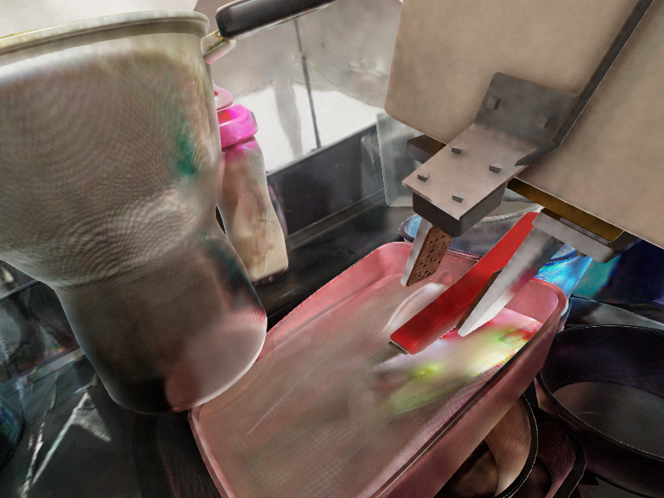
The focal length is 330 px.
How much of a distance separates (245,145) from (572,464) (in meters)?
0.309

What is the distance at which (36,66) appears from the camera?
95 millimetres

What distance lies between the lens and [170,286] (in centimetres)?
16.4

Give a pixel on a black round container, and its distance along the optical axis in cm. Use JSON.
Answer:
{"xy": [617, 358], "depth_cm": 29.4}

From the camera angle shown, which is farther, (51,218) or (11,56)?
(51,218)

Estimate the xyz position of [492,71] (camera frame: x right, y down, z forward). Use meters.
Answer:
(0.051, -0.060, 0.141)

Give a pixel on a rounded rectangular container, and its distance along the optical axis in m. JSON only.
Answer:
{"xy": [562, 465], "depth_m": 0.227}

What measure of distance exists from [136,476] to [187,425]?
0.072 metres

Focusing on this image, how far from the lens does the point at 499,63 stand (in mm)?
139

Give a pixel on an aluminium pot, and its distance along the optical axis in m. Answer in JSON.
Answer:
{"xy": [103, 120], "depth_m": 0.112}

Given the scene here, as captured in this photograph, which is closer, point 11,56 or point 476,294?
point 11,56

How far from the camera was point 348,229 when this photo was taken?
41.0 cm

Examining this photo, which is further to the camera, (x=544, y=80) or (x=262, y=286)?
(x=262, y=286)

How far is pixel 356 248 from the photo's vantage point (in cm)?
36.2

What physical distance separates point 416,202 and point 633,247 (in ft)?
0.997

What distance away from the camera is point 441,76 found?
0.513ft

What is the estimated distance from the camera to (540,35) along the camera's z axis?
0.419 ft

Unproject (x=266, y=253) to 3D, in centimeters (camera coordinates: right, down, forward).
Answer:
(-7.0, 0.8, 31.1)

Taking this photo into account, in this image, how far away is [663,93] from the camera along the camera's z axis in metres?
0.112

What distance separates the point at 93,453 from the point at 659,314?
484mm
